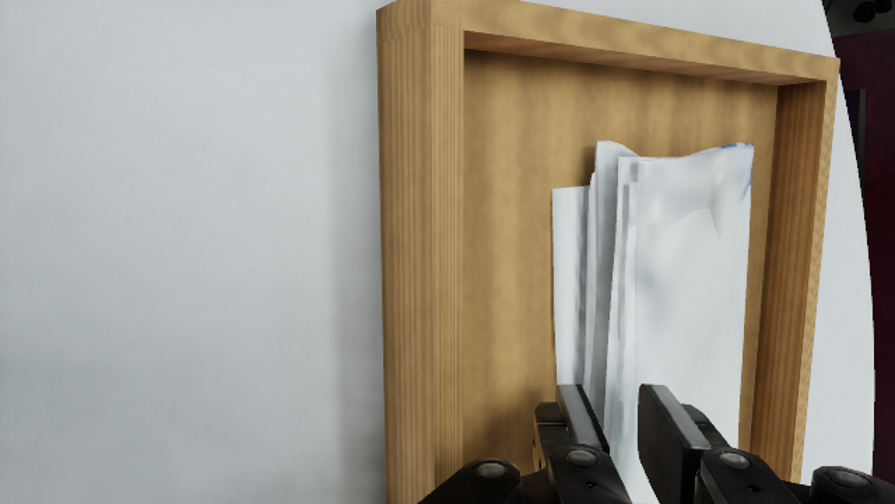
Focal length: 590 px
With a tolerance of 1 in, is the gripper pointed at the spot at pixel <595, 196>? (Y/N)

N

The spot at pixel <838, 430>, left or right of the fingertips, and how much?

Right: 6.0 in

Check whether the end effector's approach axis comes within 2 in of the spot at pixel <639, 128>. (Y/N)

N

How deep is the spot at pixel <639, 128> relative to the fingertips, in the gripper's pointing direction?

1.4 in

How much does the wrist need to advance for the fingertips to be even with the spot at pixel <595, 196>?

0.7 in

